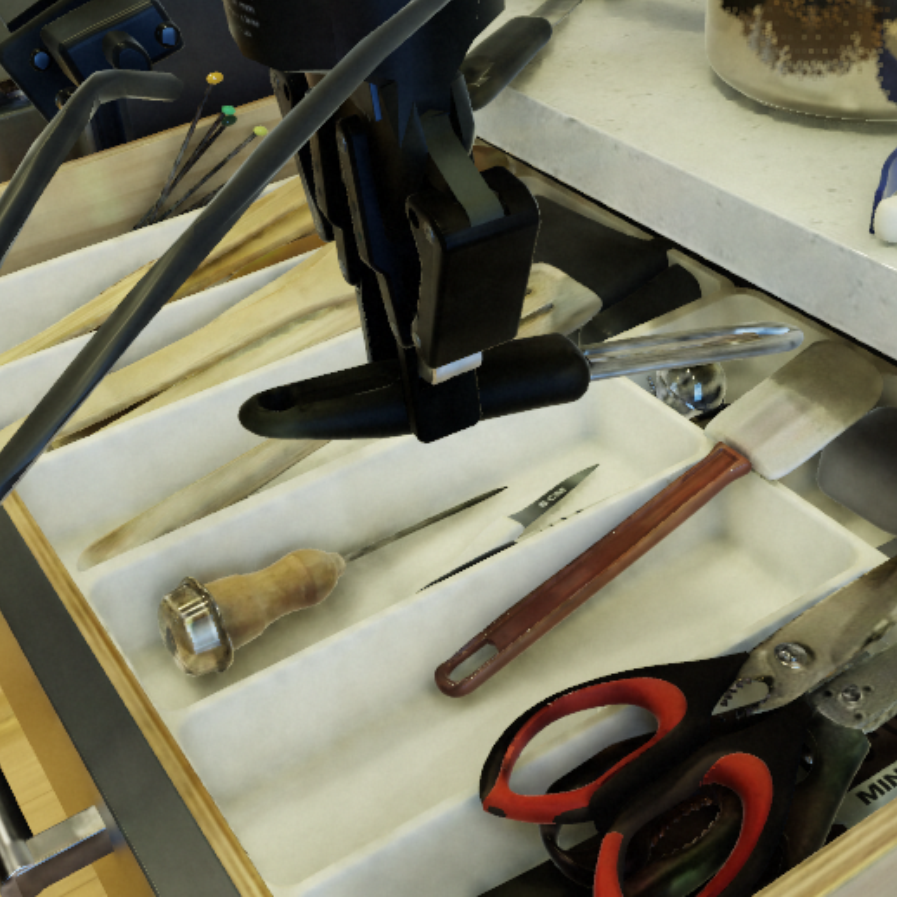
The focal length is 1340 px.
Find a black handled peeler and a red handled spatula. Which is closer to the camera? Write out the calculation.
Black handled peeler: at (518, 387), depth ≈ 42.2 cm
Red handled spatula: at (811, 392), depth ≈ 58.8 cm
Depths: 42.2 < 58.8
Answer: black handled peeler
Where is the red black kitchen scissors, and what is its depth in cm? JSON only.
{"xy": [681, 705], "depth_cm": 46.5}
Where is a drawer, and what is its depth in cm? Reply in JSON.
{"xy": [33, 603], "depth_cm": 45.8}
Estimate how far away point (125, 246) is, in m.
0.821
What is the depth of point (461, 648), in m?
0.556
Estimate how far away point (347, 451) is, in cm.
69.4
